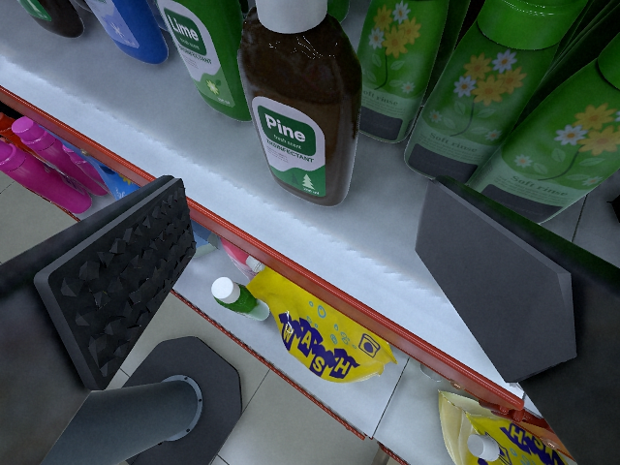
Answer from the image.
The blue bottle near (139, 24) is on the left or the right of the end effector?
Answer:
left
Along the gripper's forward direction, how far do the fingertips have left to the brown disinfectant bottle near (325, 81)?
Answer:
7 centimeters
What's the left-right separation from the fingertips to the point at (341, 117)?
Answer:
right: 2 centimeters
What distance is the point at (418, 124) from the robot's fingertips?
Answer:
17 centimeters
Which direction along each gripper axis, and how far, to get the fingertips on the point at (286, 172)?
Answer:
left: 1 centimeter, down: 2 centimeters, forward: 13 centimeters
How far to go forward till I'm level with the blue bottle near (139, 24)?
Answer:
27 centimeters
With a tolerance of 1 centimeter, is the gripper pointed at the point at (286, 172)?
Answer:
no
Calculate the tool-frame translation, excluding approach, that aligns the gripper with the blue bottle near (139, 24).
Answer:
left: 17 centimeters, up: 9 centimeters
